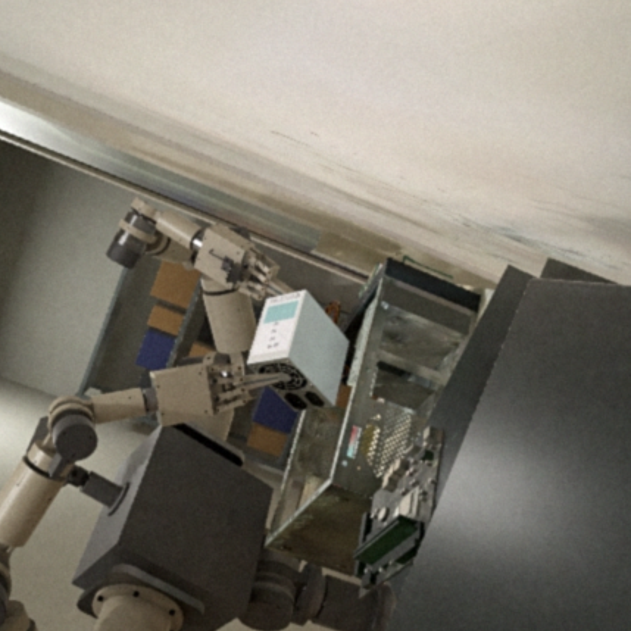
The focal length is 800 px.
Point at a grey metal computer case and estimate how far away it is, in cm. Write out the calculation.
Location: (393, 352)
Endpoints: (294, 557), (432, 275)
Span in pixels = sqrt((432 - 294)^2 + (557 - 275)^2) = 314 px
Physical span: about 54.7 cm
Distance from the camera = focal length * physical span / span in pixels = 800 * 54.7 / 314 = 139.4 cm
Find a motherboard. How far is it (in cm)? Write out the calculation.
Location: (400, 492)
Endpoints: (365, 595), (433, 426)
Span in pixels = sqrt((433 - 365)^2 + (595 - 426)^2) = 182 px
Physical span: about 22.4 cm
Distance from the camera = focal length * physical span / span in pixels = 800 * 22.4 / 182 = 98.5 cm
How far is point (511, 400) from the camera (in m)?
0.57
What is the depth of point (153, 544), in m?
1.35
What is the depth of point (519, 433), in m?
0.54
